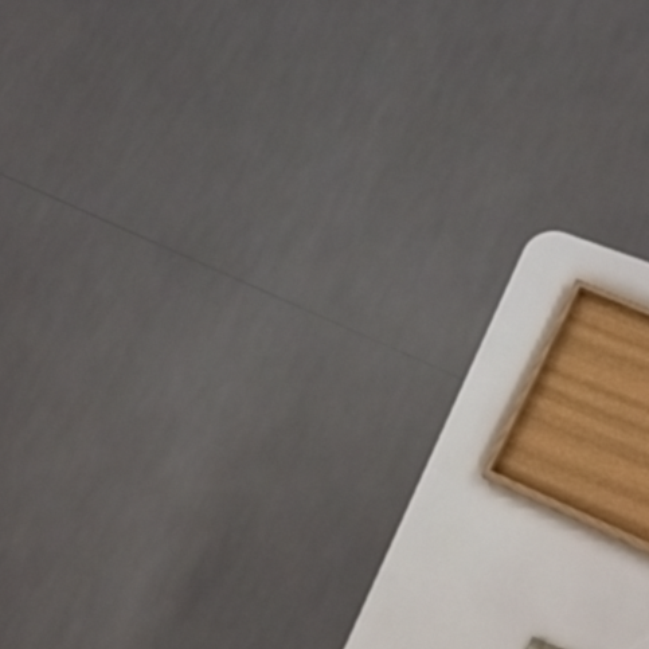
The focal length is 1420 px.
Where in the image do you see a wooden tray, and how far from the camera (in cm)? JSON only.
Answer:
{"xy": [511, 418], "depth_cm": 163.8}

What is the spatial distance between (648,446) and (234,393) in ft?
3.747

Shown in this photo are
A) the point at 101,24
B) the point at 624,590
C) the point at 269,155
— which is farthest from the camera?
the point at 101,24

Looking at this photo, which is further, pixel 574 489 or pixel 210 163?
pixel 210 163

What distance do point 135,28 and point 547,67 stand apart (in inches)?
33.39

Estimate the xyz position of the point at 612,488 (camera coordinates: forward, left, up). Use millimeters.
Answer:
(1603, -327, -186)

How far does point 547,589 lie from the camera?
1592 mm

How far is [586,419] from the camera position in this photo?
1635 millimetres

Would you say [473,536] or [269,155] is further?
[269,155]

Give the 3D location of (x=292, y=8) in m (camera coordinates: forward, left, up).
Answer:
(2.849, 0.063, 0.627)

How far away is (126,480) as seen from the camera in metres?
2.615

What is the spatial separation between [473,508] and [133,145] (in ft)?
4.696

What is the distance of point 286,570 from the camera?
248.9 cm

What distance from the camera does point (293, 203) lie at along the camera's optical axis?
106.77 inches

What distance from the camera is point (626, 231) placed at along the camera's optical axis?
8.319ft

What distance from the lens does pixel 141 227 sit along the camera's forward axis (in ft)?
9.098

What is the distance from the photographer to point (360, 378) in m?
2.569

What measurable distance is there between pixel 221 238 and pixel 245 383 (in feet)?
0.972
